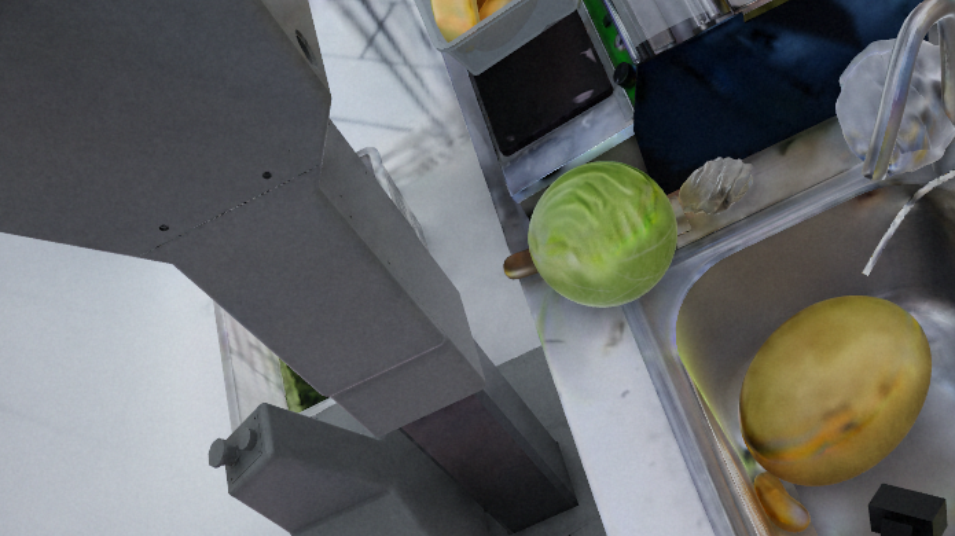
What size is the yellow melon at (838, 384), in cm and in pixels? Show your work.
True size ≈ 20.8 cm
Edge pixels: (759, 464), (910, 313)
Size in pixels = √((910 − 759)² + (464 − 313)²) = 214 px
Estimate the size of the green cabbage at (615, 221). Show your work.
True size ≈ 13.6 cm
Edge pixels: (551, 287), (655, 182)
Size in pixels = √((655 − 551)² + (287 − 182)²) = 148 px
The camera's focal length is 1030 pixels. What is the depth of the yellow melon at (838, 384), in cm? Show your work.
Depth = focal length × true size / size in pixels = 1030 × 20.8 / 214 = 100.1 cm
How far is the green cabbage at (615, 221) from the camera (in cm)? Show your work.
Depth = focal length × true size / size in pixels = 1030 × 13.6 / 148 = 94.6 cm
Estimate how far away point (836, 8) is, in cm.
94.4
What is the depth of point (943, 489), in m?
1.043
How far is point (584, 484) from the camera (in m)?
1.618
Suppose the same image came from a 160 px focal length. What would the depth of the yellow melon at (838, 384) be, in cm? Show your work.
Depth = focal length × true size / size in pixels = 160 × 20.8 / 214 = 15.6 cm
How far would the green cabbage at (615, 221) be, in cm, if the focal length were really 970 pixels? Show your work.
Depth = focal length × true size / size in pixels = 970 × 13.6 / 148 = 89.1 cm
